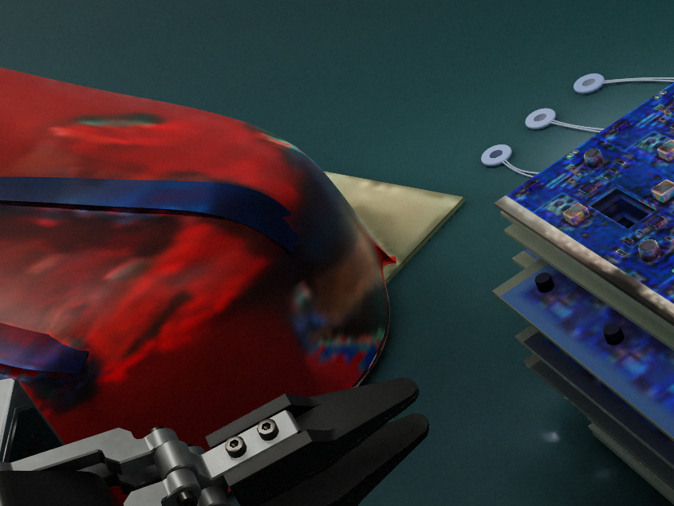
Prompt: From the camera's point of view, is the point at 564,73 or the point at 477,262 farther away? Tell me briefly.
Response: The point at 564,73, I'd say.

Prompt: By what amount is the point at 23,65 deeper than the point at 320,302? Tell me briefly.
Response: Close to 619 millimeters.

Prompt: Judge whether the point at 75,194 lies more than 820 millimeters away from the camera. Return a boolean.
Response: false

Prompt: Could you estimate how far the point at 472,306 is from the camera? Tell me briefly.
Response: Close to 594 millimeters.

Prompt: The point at 607,114 — depth? Tell me briefly.
Response: About 679 millimeters.

